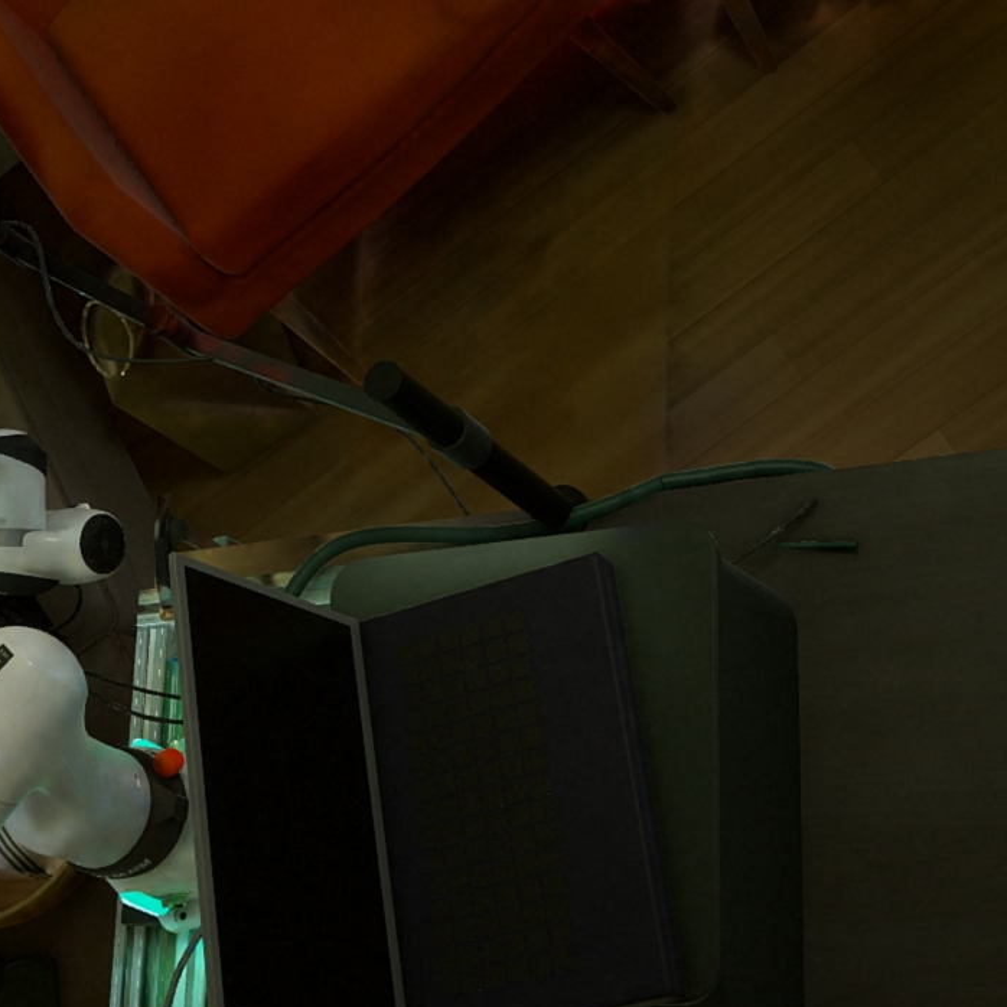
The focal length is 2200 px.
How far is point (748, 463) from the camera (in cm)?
204.7
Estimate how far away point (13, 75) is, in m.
2.717
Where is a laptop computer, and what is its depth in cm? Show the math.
Position in the image: (505, 834)
Edges: (191, 815), (648, 775)
Apparent size = √((648 − 191)² + (815 − 775)²) = 459 px
Physical size ≈ 36.2 cm
Distance = focal length × physical size ÷ apparent size = 2200 × 36.2 ÷ 459 = 173.5 cm
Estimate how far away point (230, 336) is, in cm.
288.9
